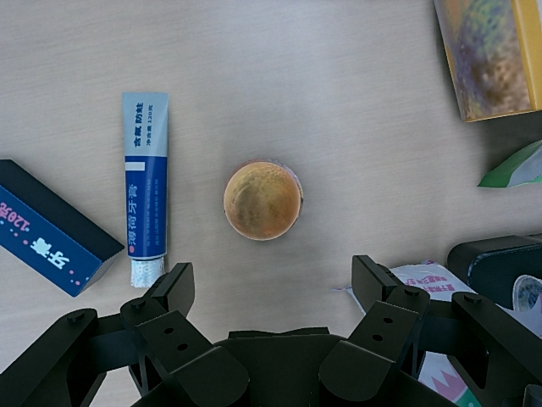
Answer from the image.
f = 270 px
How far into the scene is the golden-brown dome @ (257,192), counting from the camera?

9 inches

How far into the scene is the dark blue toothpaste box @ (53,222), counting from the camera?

10 inches

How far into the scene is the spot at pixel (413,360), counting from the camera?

3 inches

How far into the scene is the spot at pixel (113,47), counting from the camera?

10 inches

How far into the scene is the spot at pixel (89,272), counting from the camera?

10 inches

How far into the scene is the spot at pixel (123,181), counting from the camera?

11 inches

